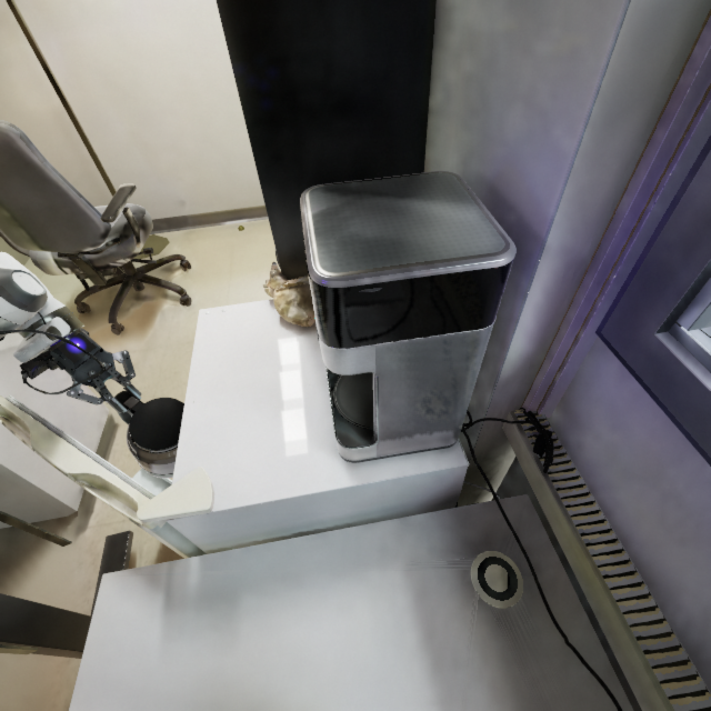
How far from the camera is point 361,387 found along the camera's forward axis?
2.142 feet

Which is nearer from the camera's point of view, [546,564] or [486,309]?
[486,309]

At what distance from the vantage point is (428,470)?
0.597m

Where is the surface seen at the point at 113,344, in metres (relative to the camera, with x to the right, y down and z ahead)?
(-1.286, -0.056, 2.025)

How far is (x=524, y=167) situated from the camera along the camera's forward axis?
418mm

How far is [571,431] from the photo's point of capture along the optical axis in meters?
0.595

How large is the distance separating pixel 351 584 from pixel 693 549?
1.484ft

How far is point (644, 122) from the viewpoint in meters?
0.329

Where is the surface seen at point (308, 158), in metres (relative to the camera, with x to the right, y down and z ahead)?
(-0.087, -0.362, 0.697)

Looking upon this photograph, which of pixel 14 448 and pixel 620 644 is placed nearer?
pixel 620 644

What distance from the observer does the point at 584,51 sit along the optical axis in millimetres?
310

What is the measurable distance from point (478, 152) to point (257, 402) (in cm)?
53.4

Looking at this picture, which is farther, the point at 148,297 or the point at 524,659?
the point at 148,297

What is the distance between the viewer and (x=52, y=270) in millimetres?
1734

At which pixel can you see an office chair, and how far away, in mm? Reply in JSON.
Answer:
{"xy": [62, 240], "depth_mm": 1561}

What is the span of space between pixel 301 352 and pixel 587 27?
613mm

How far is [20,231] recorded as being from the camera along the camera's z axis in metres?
1.528

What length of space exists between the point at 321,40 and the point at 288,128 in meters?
0.133
